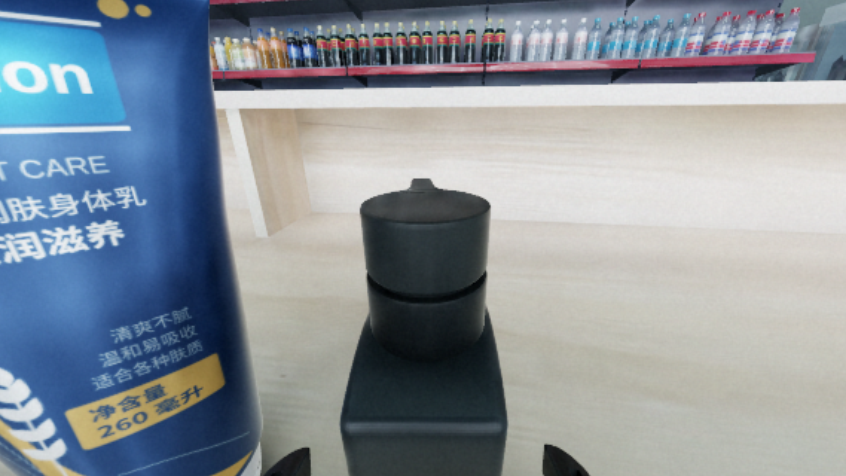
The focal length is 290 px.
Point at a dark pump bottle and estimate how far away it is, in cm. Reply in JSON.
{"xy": [412, 368], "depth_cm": 6.8}
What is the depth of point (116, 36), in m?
0.073
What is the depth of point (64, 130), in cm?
7.0
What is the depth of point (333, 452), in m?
0.145
